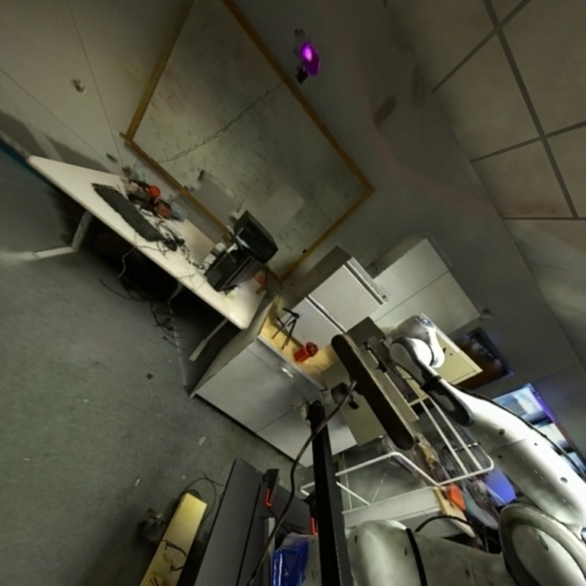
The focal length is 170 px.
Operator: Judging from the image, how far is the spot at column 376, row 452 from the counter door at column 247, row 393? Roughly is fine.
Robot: 1.6 meters
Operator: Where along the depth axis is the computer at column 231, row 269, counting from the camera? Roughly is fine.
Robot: 1.2 meters
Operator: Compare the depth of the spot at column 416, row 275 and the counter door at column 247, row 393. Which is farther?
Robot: the spot at column 416, row 275
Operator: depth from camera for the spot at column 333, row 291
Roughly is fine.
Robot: 1.1 meters
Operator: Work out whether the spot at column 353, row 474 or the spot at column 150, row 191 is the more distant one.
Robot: the spot at column 353, row 474
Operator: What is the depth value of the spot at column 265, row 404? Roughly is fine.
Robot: 1.3 meters
